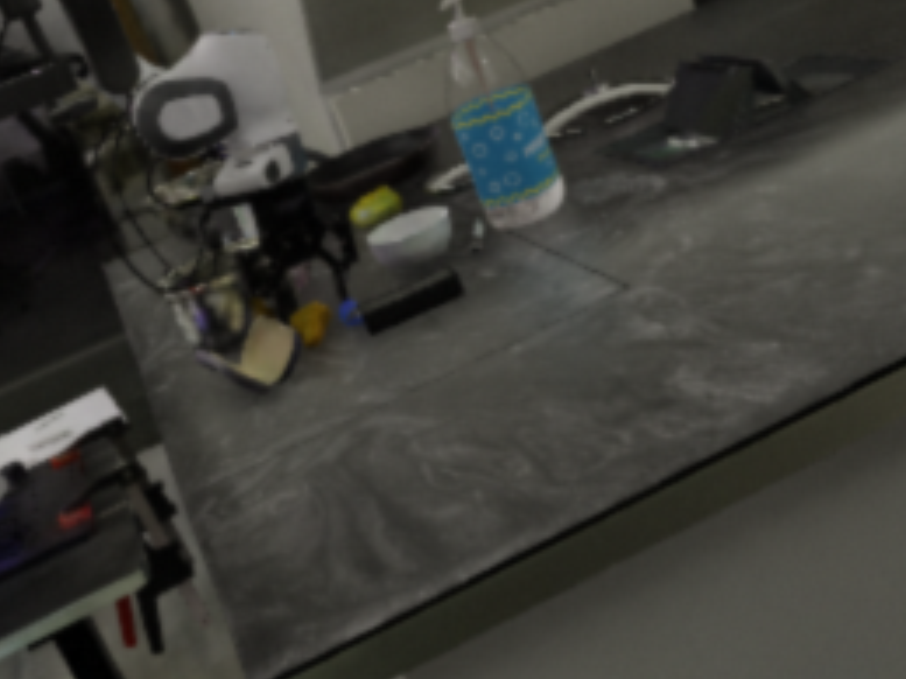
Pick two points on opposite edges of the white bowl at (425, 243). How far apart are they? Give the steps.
Physical size ≈ 11.0 cm
Opposite edges: (374, 258), (450, 220)
Size in the image = √((450 - 374)² + (258 - 220)²) = 85 px
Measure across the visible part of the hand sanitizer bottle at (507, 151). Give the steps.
Physical size ≈ 24.9 cm
Opposite edges: (466, 38), (534, 223)
Size in the image = √((534 - 466)² + (223 - 38)²) = 197 px
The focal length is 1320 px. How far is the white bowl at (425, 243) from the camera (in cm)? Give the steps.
Distance from the camera = focal length × physical size / size in the image = 1320 × 11.0 / 85 = 170.8 cm
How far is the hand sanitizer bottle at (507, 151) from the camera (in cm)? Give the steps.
Distance from the camera = focal length × physical size / size in the image = 1320 × 24.9 / 197 = 166.8 cm
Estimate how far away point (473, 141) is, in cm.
167.7
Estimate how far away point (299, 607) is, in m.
1.000
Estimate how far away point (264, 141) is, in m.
1.510
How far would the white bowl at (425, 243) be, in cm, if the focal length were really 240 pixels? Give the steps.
Distance from the camera = focal length × physical size / size in the image = 240 × 11.0 / 85 = 31.1 cm
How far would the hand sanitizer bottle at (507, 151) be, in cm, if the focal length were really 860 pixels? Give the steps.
Distance from the camera = focal length × physical size / size in the image = 860 × 24.9 / 197 = 108.7 cm
